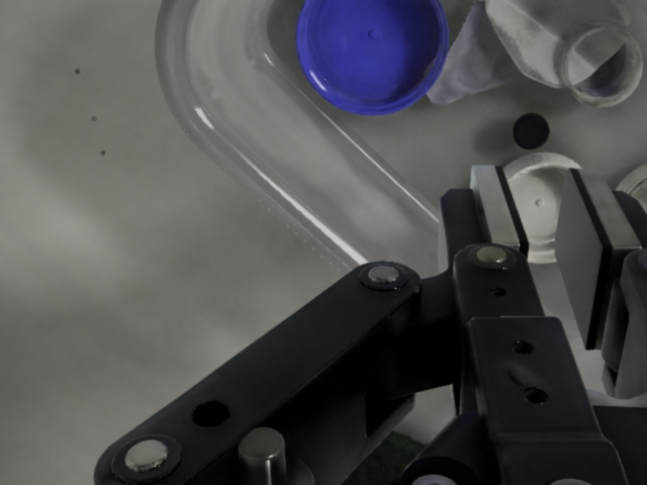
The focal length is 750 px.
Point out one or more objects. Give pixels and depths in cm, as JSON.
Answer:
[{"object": "black stopper", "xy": [538, 129], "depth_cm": 20.7}]

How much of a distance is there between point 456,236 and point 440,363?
0.028 m

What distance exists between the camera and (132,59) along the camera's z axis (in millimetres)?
220

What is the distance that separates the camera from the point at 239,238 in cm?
24.2

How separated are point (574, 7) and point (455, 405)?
0.120 meters

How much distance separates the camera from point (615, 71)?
0.205m

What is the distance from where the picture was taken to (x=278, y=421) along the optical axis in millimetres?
94

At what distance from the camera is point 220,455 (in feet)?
0.283

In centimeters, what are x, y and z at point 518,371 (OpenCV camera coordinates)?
(2.3, 1.5, 8.9)

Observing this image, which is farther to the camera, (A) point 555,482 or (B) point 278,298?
(B) point 278,298

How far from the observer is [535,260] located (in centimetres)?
22.2

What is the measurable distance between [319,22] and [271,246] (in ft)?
0.239

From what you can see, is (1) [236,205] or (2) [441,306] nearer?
(2) [441,306]

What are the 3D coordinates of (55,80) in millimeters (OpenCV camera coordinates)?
(-79, -48, 225)

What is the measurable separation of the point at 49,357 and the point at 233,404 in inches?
7.75

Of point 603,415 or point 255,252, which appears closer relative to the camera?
point 603,415

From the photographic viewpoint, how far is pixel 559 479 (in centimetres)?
7.1

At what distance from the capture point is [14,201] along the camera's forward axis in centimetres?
24.3
